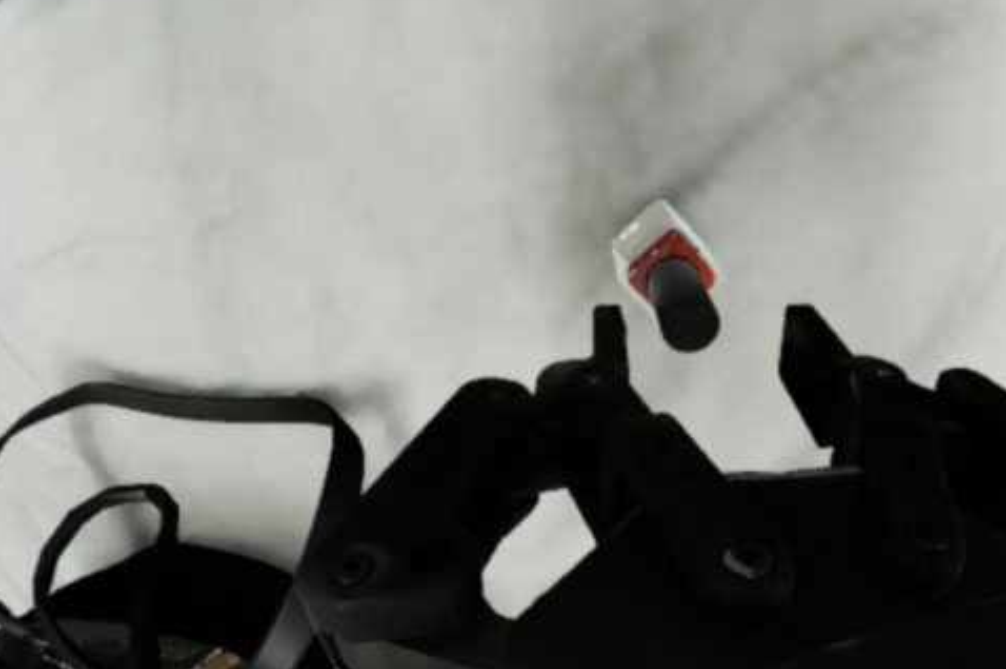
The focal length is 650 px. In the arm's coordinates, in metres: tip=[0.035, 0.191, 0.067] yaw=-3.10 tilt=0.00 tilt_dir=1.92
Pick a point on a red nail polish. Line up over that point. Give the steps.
Red nail polish: pixel (632, 261)
Where the gripper would land: (696, 322)
Gap right in the picture ≈ -0.015 m
Gap up in the picture ≈ 0.005 m
Picture right, in the arm's axes = (cos(yaw), sin(yaw)) = (cos(-3.10), sin(-3.10)) = (-0.999, -0.042)
Picture up, in the arm's axes = (-sin(yaw), cos(yaw)) = (0.042, -0.999)
Move = gap right × picture right + gap up × picture up = -0.015 × (-0.999, -0.042) + 0.005 × (0.042, -0.999) = (0.015, -0.004) m
New position = tip + move = (0.035, 0.191) + (0.015, -0.004) = (0.050, 0.187) m
Distance to move = √(0.015² + (-0.004)²) = 0.016 m
Lined up before moving (within 0.02 m)? 0.016 < 0.02, so yes
